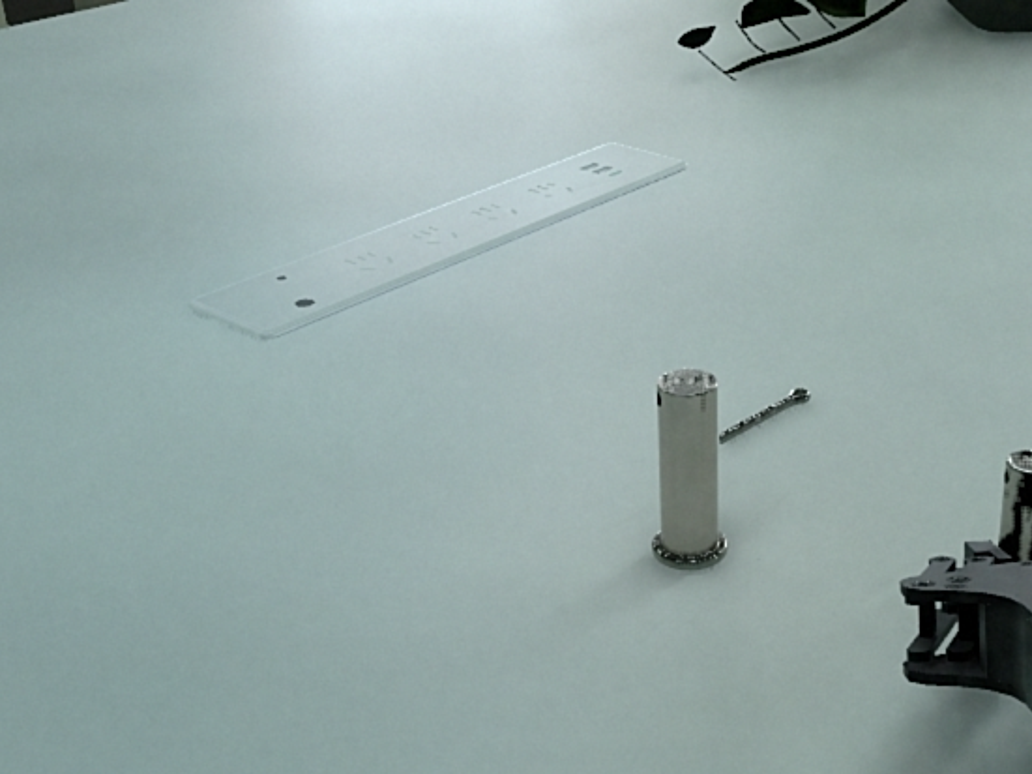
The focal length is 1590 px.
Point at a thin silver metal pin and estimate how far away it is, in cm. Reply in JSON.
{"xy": [1017, 506], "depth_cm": 45.5}
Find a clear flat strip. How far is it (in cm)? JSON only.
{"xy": [504, 218], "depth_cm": 81.4}
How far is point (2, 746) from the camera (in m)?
0.456
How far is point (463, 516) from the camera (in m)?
0.564
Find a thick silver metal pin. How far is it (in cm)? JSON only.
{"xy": [682, 460], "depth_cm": 51.4}
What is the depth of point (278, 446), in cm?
61.1
